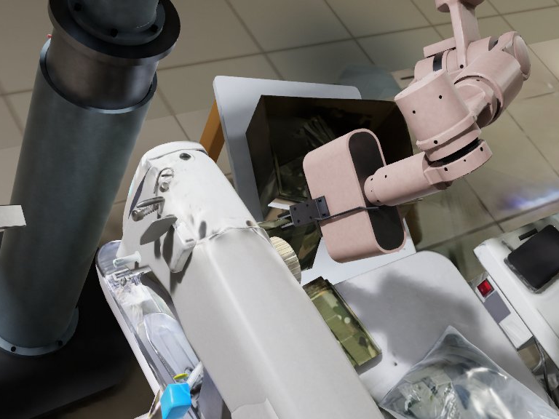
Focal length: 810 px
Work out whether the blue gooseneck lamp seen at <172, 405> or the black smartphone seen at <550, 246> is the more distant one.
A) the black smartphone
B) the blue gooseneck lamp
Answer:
A)
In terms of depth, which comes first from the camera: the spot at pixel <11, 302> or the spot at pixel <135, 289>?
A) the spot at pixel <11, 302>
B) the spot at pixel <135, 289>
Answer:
B)
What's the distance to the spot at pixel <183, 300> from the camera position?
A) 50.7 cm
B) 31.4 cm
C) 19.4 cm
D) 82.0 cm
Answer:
D)
